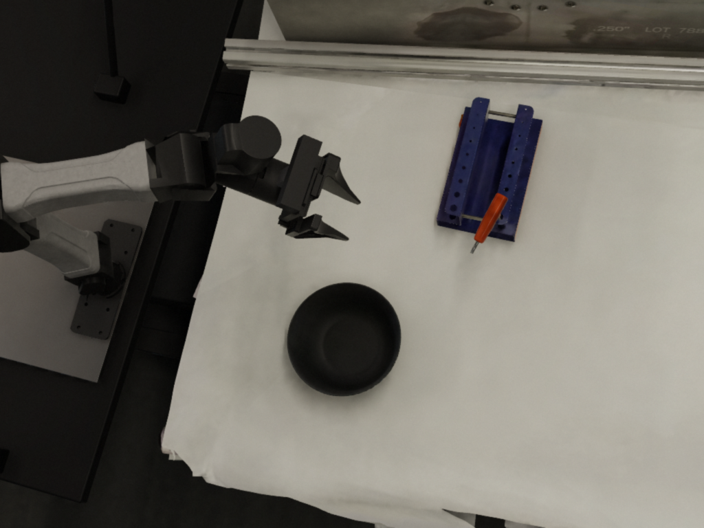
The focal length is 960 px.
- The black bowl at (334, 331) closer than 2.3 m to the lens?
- Yes.
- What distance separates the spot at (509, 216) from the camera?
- 1.45 m.
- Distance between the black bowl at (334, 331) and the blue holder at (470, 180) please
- 0.31 m.
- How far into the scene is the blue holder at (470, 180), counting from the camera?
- 1.45 m.
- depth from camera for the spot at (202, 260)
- 2.27 m.
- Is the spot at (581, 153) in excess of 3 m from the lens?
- No.
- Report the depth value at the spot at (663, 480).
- 1.36 m.
